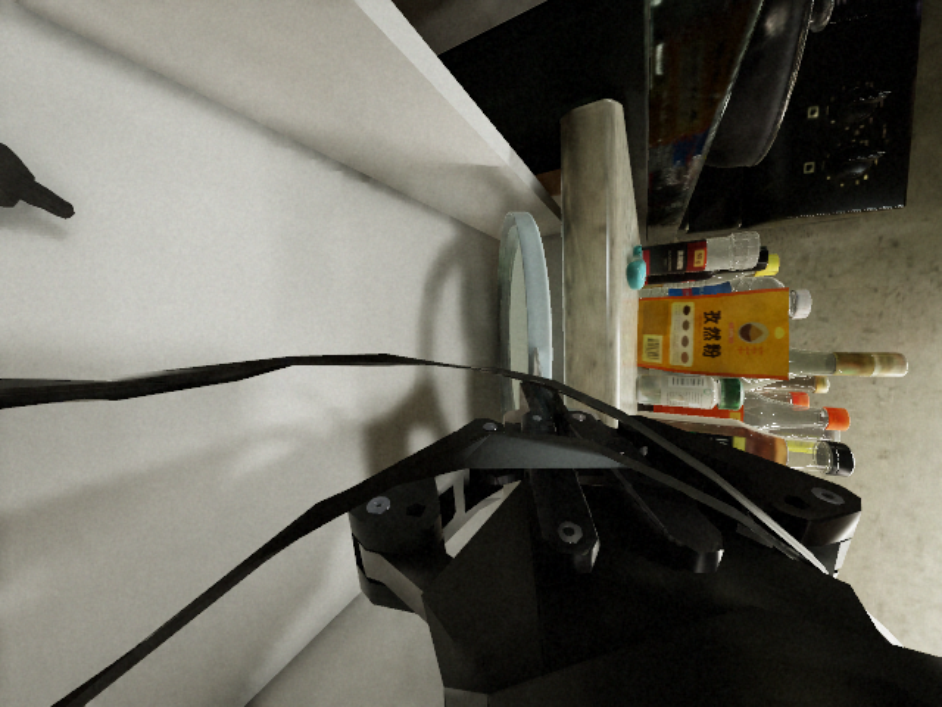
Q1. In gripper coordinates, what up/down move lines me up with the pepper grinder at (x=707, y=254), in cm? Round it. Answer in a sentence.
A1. In the gripper's own frame, the vertical correction needed to align with the pepper grinder at (x=707, y=254) is 7 cm up.

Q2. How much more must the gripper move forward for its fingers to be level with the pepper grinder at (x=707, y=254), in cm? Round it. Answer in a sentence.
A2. For the fingertips to be even with the pepper grinder at (x=707, y=254), the arm must advance 31 cm.

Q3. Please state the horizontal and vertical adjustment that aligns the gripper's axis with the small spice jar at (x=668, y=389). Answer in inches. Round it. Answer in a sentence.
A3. To line the gripper up with the small spice jar at (x=668, y=389) in its own frame, it should move 9 in right and 4 in down.

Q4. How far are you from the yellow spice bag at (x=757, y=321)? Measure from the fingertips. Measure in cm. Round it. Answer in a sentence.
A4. The gap from the gripper tips to the yellow spice bag at (x=757, y=321) is around 43 cm.

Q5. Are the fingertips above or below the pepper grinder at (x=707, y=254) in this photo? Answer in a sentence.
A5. In the photo, the fingertips are below the pepper grinder at (x=707, y=254).

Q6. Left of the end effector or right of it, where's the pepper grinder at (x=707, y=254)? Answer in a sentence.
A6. From the hand's current position, the pepper grinder at (x=707, y=254) is to the right.

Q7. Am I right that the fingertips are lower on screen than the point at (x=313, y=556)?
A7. No.

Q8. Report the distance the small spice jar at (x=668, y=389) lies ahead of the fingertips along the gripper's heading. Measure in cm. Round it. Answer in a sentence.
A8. Moving straight along its axis, the tool tip reaches the level of the small spice jar at (x=668, y=389) after 24 cm.

